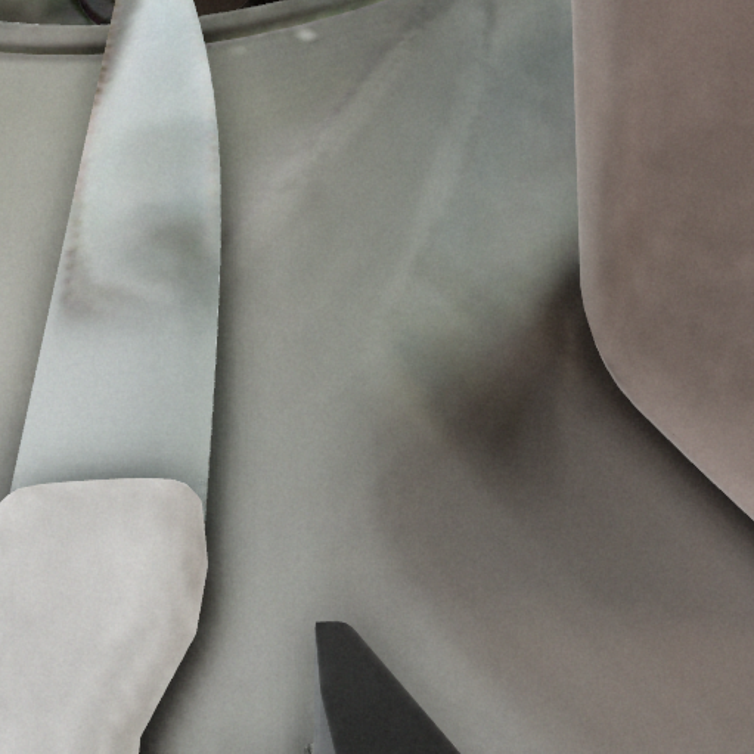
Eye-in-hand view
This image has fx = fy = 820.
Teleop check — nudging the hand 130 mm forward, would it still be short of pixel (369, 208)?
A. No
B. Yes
A.
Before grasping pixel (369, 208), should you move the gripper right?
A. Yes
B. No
A.
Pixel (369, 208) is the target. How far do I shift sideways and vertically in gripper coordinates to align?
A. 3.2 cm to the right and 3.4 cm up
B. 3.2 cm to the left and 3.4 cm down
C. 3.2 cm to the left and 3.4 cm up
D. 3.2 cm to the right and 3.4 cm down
A.
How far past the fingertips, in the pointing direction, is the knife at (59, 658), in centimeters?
0.6 cm.
